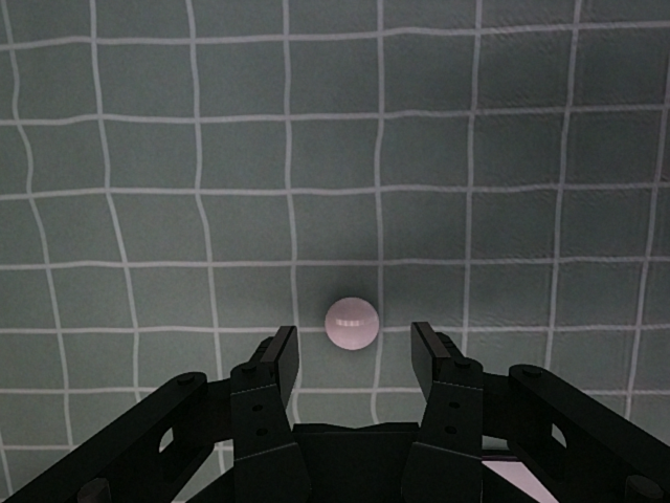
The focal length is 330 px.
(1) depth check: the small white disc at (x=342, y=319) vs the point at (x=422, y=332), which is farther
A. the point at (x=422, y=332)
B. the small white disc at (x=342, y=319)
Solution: B
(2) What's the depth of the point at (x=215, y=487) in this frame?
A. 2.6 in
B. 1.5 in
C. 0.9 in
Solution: A
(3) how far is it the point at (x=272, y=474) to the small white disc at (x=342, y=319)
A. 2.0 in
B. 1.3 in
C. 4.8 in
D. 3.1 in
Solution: C
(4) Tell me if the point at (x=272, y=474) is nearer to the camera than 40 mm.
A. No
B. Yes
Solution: A
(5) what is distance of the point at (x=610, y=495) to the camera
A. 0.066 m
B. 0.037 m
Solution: A
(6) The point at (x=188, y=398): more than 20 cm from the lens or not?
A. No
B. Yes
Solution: A
